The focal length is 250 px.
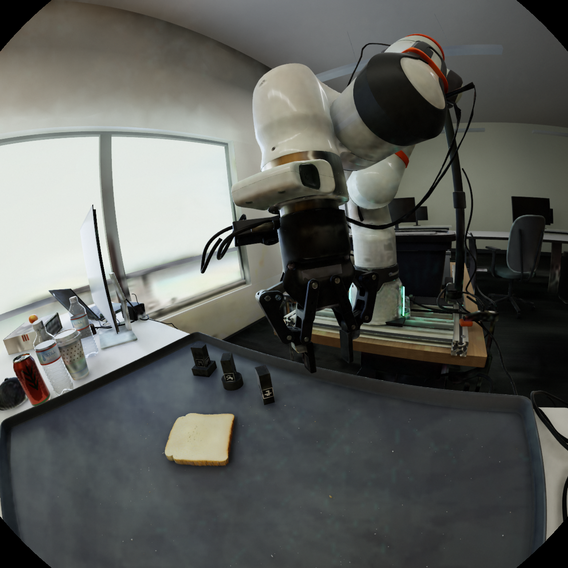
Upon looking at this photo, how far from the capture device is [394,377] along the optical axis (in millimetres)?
803

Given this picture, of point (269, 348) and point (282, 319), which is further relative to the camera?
point (269, 348)

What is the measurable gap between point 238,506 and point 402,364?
64.1 cm

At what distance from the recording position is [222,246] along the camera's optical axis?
0.833 ft

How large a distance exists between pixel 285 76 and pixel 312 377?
0.484m

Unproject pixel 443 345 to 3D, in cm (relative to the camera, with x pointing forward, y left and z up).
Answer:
(49.5, -37.2, -14.2)

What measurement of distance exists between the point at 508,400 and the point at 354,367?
1520 mm

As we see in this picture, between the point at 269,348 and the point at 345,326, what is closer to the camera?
the point at 345,326

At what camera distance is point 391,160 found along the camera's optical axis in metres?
0.468

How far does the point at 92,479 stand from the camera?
0.215 meters

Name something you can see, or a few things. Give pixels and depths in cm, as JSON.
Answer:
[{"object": "bread slice", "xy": [192, 439], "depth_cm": 31.4}, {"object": "water bottle", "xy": [55, 367], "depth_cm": 38.8}, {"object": "black block", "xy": [204, 364], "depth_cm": 51.3}, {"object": "monitor", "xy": [86, 231], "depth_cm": 62.1}, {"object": "red drink can", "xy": [28, 365], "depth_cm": 34.2}]

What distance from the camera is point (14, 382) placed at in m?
0.347

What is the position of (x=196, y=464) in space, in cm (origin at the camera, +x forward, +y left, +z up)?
(27.3, 12.1, -25.0)

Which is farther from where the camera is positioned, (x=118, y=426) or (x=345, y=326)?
(x=118, y=426)

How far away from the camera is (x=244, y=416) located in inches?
14.91

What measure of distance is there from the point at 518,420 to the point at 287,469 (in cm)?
35.4

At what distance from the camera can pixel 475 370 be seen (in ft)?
1.679

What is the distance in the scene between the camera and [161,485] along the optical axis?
23.3 centimetres
